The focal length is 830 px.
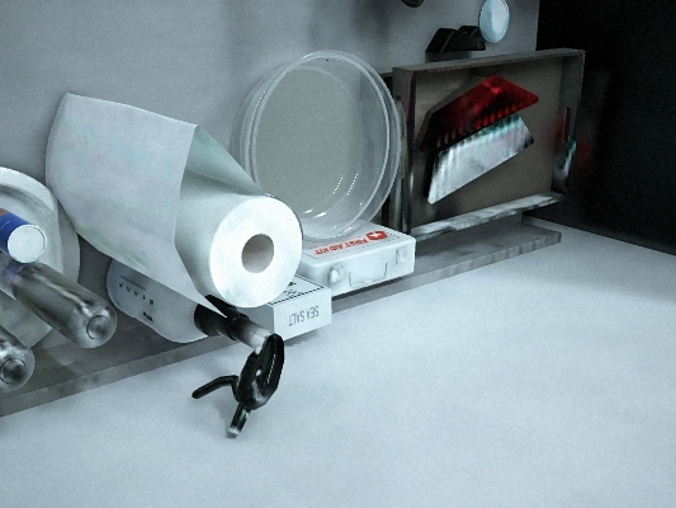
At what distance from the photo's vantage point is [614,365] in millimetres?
1026

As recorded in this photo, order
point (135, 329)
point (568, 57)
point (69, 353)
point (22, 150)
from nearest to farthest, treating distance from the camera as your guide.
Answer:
point (22, 150), point (69, 353), point (135, 329), point (568, 57)

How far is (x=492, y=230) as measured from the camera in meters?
1.52

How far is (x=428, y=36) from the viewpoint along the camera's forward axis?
1308 mm

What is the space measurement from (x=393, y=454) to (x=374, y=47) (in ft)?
2.15

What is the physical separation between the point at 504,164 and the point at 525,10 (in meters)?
0.28

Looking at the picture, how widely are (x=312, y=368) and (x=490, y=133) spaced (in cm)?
52.1

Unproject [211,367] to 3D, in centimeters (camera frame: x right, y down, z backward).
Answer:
(-15.3, 13.7, -100.8)

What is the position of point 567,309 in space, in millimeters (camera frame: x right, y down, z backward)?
(334, 80, -1204)

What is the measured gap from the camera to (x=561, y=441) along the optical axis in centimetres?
85.1

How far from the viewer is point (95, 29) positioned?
95.5cm

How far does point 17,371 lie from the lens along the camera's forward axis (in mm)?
755

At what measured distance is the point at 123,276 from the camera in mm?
1010

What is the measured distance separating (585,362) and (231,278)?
1.573ft

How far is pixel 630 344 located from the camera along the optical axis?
1086 mm

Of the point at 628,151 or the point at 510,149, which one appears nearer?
the point at 510,149

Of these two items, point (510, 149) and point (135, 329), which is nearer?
point (135, 329)

